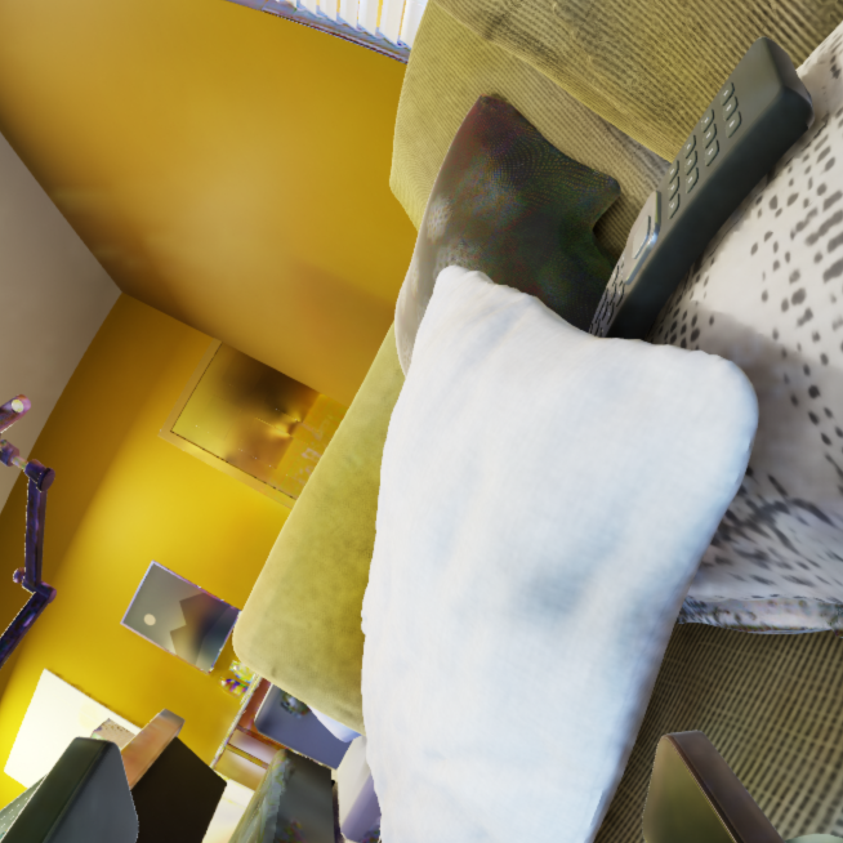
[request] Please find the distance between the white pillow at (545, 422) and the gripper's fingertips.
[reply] 8.8 centimetres.
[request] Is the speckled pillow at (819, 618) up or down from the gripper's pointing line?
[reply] Down.
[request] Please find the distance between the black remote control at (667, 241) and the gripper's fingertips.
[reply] 19.8 centimetres.
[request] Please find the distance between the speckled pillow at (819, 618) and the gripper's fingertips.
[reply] 23.4 centimetres.
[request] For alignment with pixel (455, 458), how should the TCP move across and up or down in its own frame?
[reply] Right by 2.1 centimetres, up by 3.3 centimetres.
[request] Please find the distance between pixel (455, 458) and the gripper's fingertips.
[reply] 10.5 centimetres.
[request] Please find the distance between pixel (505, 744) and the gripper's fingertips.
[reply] 8.5 centimetres.
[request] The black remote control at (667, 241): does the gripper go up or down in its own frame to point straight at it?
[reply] Up.
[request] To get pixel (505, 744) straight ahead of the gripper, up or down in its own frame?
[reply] Down.
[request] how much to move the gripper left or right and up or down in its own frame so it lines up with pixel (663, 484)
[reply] Right by 5.8 centimetres, up by 4.0 centimetres.
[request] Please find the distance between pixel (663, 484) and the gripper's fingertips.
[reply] 7.7 centimetres.
